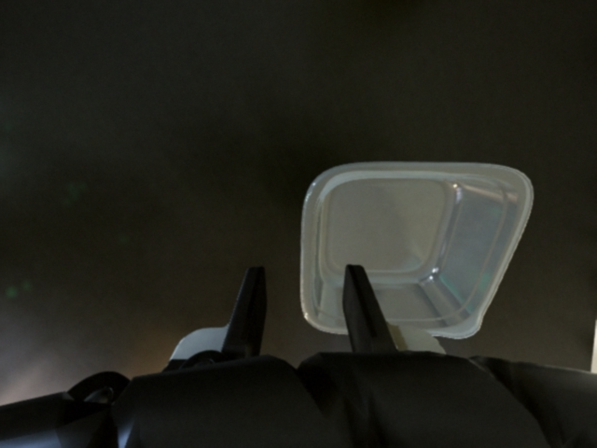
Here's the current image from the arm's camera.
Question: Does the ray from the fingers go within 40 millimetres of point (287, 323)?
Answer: No

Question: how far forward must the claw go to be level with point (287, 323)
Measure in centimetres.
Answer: 4.7 centimetres

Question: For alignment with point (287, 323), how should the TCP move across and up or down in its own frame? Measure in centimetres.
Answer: 1.0 centimetres left, 7.2 centimetres down

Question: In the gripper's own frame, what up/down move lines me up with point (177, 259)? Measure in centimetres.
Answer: 1.9 centimetres down

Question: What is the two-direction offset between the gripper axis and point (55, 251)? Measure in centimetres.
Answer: 15.1 centimetres left, 1.4 centimetres down

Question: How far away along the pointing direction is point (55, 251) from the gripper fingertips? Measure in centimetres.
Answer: 4.8 centimetres

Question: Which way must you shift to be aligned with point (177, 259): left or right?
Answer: Left

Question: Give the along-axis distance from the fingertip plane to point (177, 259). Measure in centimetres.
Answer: 4.7 centimetres

